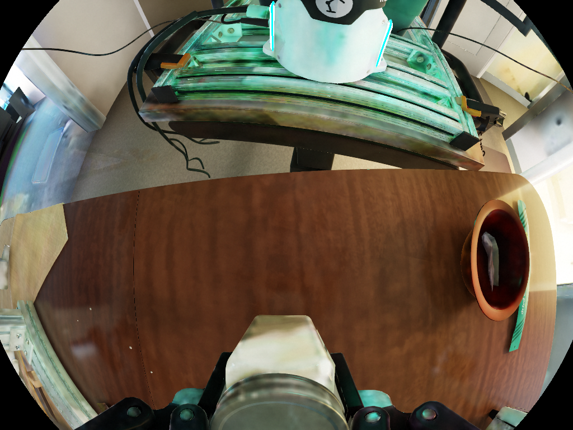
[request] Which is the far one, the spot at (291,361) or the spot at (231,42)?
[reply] the spot at (231,42)
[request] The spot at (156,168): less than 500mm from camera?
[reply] no
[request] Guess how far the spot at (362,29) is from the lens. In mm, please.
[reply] 165mm
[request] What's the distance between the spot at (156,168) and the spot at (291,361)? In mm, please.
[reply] 1328mm
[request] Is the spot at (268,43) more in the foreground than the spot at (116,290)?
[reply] no
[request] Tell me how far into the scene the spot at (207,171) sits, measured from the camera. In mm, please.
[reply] 1082mm
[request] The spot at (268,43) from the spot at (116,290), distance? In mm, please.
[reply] 401mm
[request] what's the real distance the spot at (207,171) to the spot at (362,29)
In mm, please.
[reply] 1049mm
